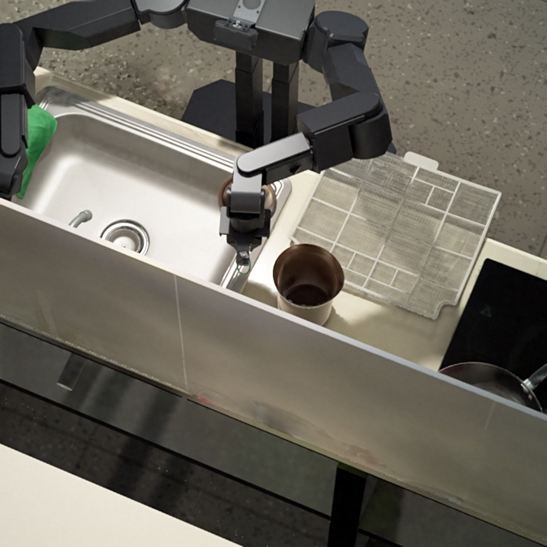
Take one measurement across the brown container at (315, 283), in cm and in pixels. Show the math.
Actual span ≈ 15.0 cm
Edges: (273, 267), (338, 293)
Span in pixels = √((338 − 273)² + (293 − 267)²) = 70 px
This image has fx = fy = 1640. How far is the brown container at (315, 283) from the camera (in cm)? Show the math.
Depth = focal length × actual span ÷ span in pixels = 1640 × 15.0 ÷ 70 = 351.4 cm
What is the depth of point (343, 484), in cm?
358.2
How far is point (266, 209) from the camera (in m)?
3.302
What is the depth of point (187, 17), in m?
3.588
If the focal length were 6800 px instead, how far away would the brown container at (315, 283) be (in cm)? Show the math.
Depth = focal length × actual span ÷ span in pixels = 6800 × 15.0 ÷ 70 = 1457.1 cm
